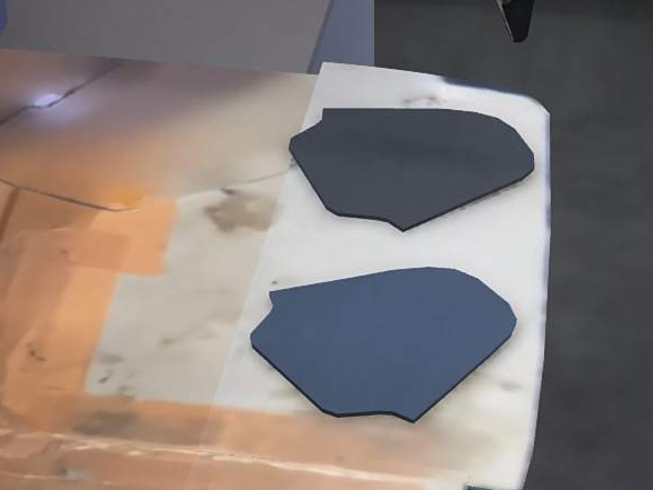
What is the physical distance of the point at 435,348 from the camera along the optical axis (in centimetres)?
121.1

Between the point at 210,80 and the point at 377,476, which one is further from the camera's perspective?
the point at 210,80

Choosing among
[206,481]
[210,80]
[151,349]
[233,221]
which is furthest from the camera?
[210,80]

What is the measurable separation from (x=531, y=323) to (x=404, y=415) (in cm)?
9.9

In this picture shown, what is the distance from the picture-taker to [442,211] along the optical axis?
4.267ft

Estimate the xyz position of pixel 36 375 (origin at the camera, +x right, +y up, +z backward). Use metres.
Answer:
(-0.133, -0.060, -1.199)

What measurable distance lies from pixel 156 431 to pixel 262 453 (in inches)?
1.98

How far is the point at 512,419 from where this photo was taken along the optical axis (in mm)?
1178

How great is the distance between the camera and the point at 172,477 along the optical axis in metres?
1.140

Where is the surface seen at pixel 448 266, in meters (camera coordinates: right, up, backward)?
(0.059, -0.010, -1.270)

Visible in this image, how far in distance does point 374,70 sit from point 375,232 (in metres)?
0.150

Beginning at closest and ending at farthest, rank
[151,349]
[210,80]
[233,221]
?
[151,349] < [233,221] < [210,80]

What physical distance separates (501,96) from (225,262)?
0.212 m

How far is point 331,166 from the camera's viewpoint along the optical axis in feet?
4.363

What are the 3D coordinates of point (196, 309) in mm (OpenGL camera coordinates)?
(-62, -30, -1238)

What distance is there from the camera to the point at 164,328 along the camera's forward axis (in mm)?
1226

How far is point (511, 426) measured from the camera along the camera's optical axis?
1174 mm

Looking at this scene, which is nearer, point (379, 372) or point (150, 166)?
point (379, 372)

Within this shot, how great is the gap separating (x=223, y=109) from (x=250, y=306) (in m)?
0.174

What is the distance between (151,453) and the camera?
115.3cm

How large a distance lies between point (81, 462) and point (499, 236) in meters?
0.262

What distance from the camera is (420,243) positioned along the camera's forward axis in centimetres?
128.3
